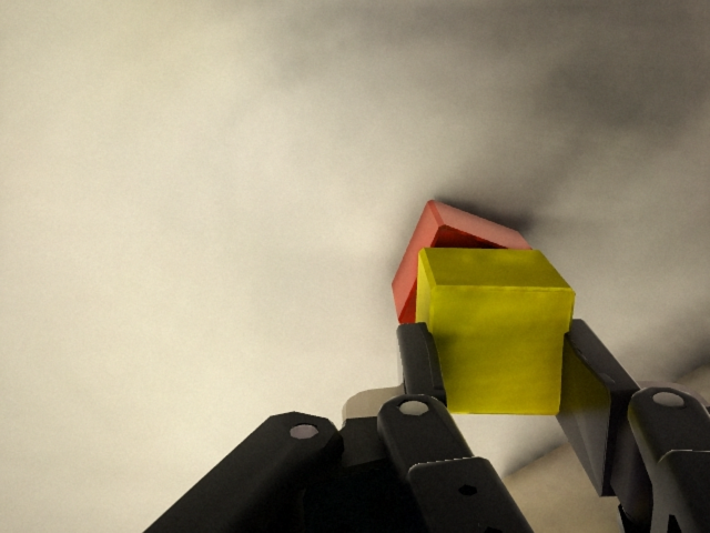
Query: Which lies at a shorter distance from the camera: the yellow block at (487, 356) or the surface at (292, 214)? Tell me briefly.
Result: It's the yellow block at (487, 356).
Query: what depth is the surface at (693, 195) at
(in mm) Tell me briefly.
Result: I'd say 216 millimetres.
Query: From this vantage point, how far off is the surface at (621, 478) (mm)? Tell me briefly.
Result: It's 132 millimetres away.
